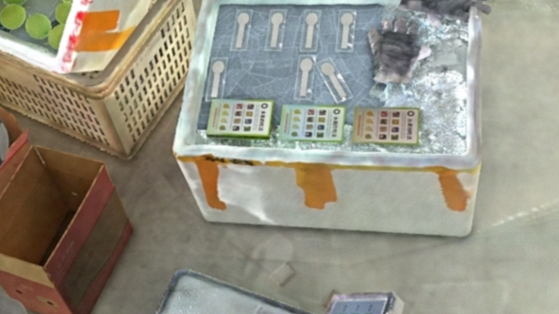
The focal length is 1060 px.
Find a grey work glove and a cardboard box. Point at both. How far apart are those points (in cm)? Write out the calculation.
Grey work glove: pixel (396, 42), depth ≈ 217.3 cm
Cardboard box: pixel (66, 250), depth ≈ 210.3 cm
Gap across the image ≈ 78.9 cm
Depth gap = 217.3 - 210.3 = 7.0 cm
Distance = √(gap across the image² + depth gap²) = √(78.9² + 7.0²) = 79.2 cm
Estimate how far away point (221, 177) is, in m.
2.164
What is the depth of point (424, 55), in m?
2.154
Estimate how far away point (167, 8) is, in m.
2.355
